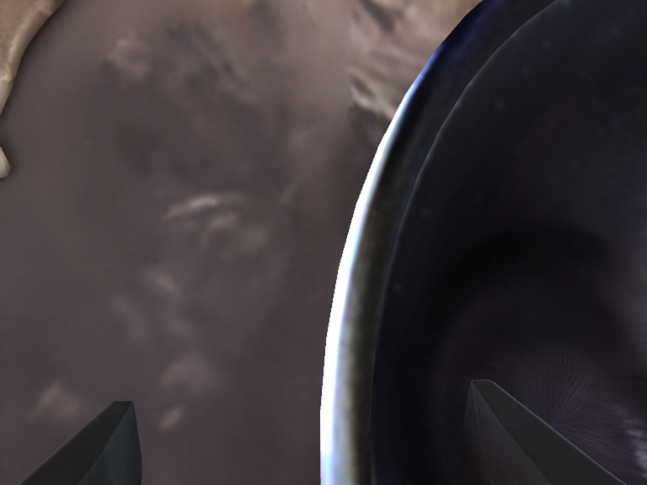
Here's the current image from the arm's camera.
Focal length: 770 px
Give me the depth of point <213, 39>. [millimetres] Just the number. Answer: 178
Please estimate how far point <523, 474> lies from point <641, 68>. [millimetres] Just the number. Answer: 116
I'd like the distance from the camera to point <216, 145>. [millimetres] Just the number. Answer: 174
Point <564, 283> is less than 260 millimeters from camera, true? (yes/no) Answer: Yes.
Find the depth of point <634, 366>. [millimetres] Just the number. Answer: 208
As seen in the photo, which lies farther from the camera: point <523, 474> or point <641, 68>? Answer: point <641, 68>
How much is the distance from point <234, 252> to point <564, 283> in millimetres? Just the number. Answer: 89
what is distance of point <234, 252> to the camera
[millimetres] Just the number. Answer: 170
